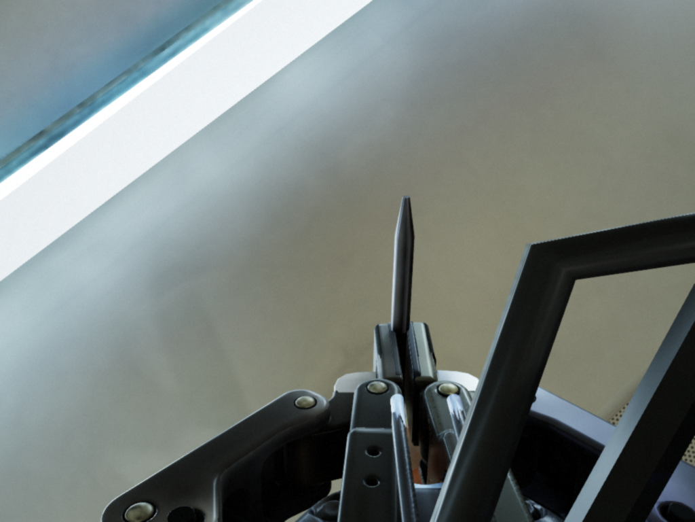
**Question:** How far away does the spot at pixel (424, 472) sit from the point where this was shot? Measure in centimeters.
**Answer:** The depth is 17.0 centimeters.

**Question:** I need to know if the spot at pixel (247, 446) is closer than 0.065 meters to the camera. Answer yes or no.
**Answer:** no

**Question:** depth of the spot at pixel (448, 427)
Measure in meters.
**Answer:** 0.151 meters from the camera.

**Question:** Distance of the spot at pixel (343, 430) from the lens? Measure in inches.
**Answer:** About 6.3 inches.

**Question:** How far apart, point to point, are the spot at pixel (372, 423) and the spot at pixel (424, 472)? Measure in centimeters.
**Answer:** My estimate is 2.9 centimeters.

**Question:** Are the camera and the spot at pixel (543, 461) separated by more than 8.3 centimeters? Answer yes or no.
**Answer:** yes

